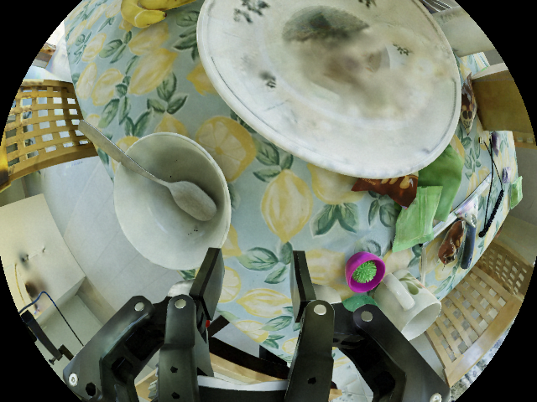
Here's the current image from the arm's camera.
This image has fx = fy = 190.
Which way is the surface at <112, 59> from the hand, and how far along each of the hand's axes? No need to be exact.
Head 10in left, 9in up and 7in forward.
Estimate how far the metal spoon at <187, 195> sits to the left or right of the gripper tips. No need to be exact.
4in left, roughly.
For the green packet at <410, 233>, what's the left/right correction for the gripper? No need to be exact.
For the green packet at <410, 233>: 9in right.
how much do we shift the wrist sideways to center the fingers on the surface at <155, 159>
No need to be exact.
It's 5in left.
What movement along the gripper's own three axes takes its tips to the surface at <129, 78>? No need to be exact.
8in left, 7in up and 7in forward, gripper frame.
Before grasping, in my camera's picture, do I need to go up or down to point straight at the surface at <155, 159>?
Shift up.
